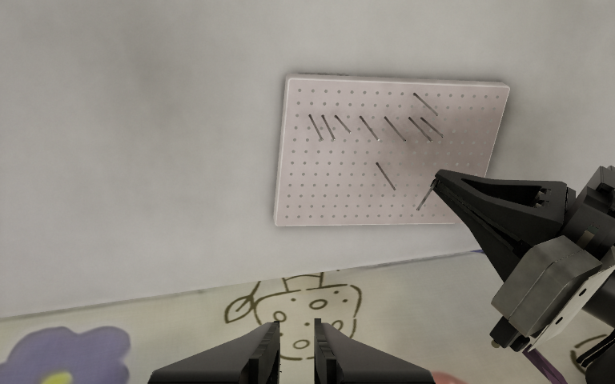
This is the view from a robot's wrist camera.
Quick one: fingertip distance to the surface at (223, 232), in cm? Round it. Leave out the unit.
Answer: 26
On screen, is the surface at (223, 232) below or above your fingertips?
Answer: above
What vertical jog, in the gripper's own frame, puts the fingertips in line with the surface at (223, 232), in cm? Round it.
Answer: down by 6
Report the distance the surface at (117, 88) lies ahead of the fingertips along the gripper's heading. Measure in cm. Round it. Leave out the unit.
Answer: 21
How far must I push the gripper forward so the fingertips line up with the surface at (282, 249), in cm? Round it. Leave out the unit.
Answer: 26
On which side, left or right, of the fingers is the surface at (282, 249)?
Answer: left
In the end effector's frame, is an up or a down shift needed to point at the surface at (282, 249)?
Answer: down
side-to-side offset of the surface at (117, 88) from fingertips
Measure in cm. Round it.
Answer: left by 13
